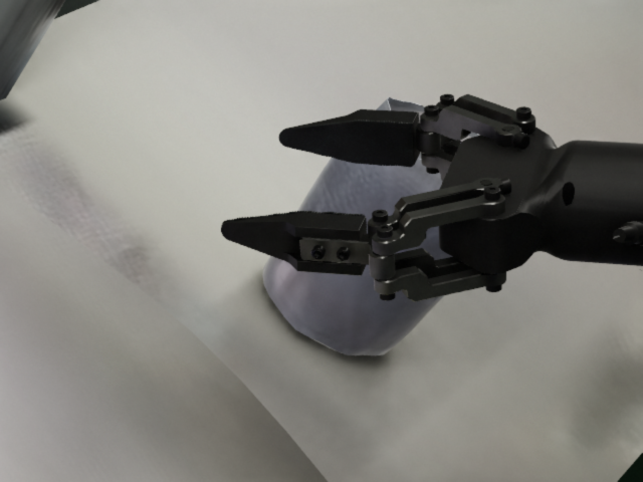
Operator: If I'm looking through this camera, how far away is the spot at pixel 17,365? A rough figure will do.
Robot: 96 centimetres
Operator: Tell me the distance from the camera to the spot at pixel 171,306. A rough figure will do.
Robot: 106 centimetres
Operator: distance camera the spot at pixel 372,79
A rough figure will do.
Robot: 139 centimetres
